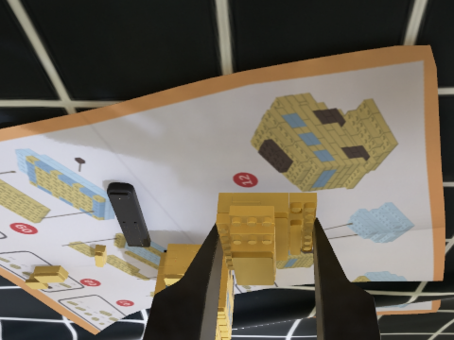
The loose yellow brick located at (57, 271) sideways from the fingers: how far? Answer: Left 9.4 centimeters.
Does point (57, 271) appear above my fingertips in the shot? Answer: No.
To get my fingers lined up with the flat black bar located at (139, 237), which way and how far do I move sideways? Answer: Left 5.0 centimeters.
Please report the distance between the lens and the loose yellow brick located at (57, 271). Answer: ~20.5 centimeters.
